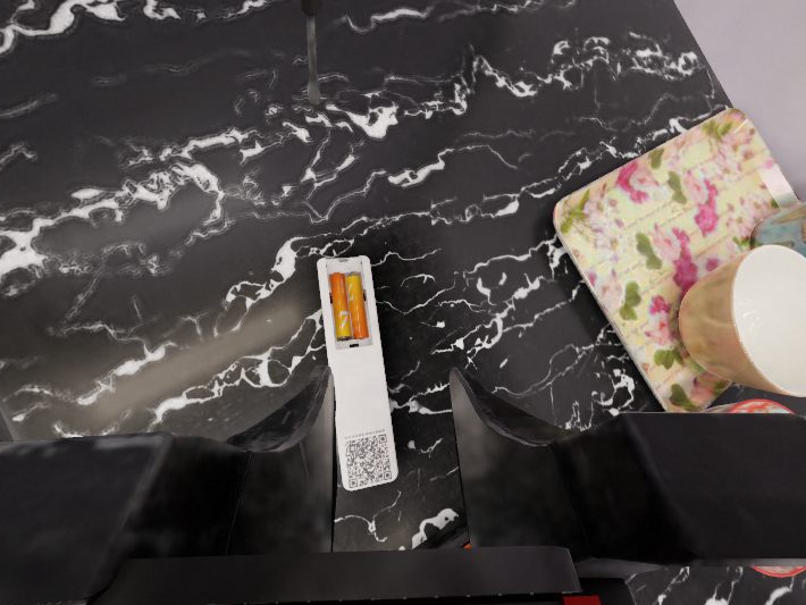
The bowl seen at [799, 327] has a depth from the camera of 27 cm.
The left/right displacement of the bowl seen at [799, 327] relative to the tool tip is 34 cm right.
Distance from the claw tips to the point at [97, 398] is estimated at 19 cm.
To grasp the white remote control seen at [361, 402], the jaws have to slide left.
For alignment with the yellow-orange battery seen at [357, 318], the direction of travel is left.
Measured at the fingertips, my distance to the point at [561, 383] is 18 cm.
